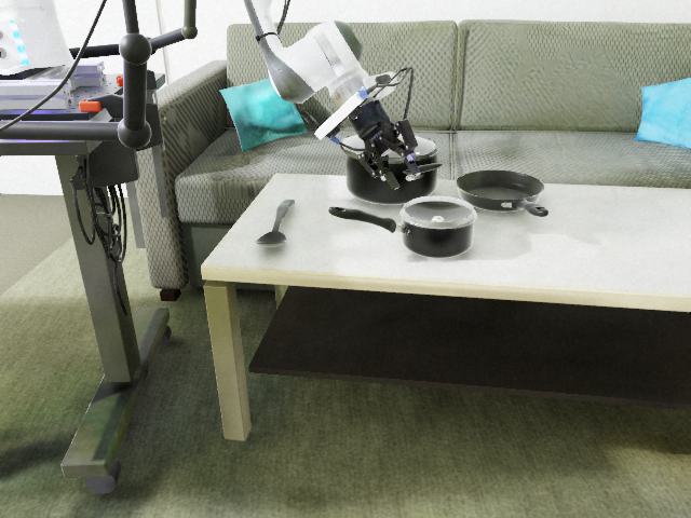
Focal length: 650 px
At what distance from the camera does the small black saucepan at column 456, row 236 appear?
A: 1.3 meters
B: 0.3 meters
C: 0.7 meters
A
Is the spot at pixel column 611, row 507 or the black frying pan at column 469, row 187 the nearer one?
A: the spot at pixel column 611, row 507
B: the black frying pan at column 469, row 187
A
the spot at pixel column 158, row 379 vs the black cooking spoon at column 281, row 213, which is further away
A: the spot at pixel column 158, row 379
B: the black cooking spoon at column 281, row 213
A
Depth estimate for the spot at pixel column 78, row 464, please.
A: 2.3 meters
B: 0.7 meters
C: 1.3 meters
C
in the picture how much farther away the spot at pixel column 536, row 15 is than the spot at pixel column 117, row 168
A: 3.8 meters
B: 1.1 meters
C: 2.1 meters
D: 0.6 meters
B
Report the depth value at the spot at pixel column 117, row 326.
A: 1.5 meters
B: 1.0 meters
C: 2.1 meters
A
